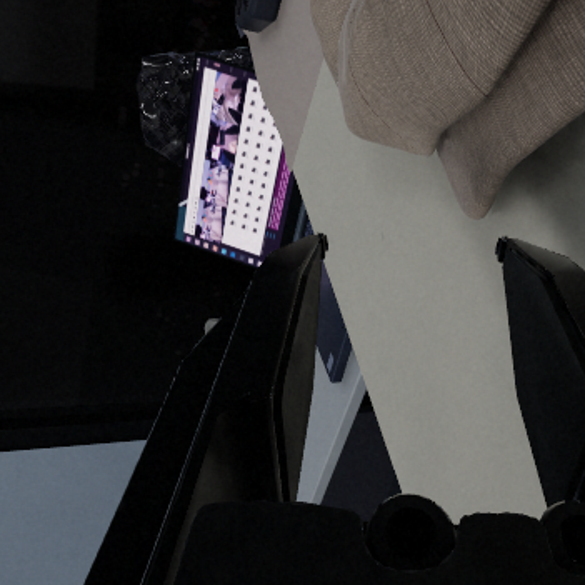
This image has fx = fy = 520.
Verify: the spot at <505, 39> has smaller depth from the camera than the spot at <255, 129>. Yes
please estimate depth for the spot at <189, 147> 863 millimeters.
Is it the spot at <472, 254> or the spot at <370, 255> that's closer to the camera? The spot at <472, 254>, it seems.
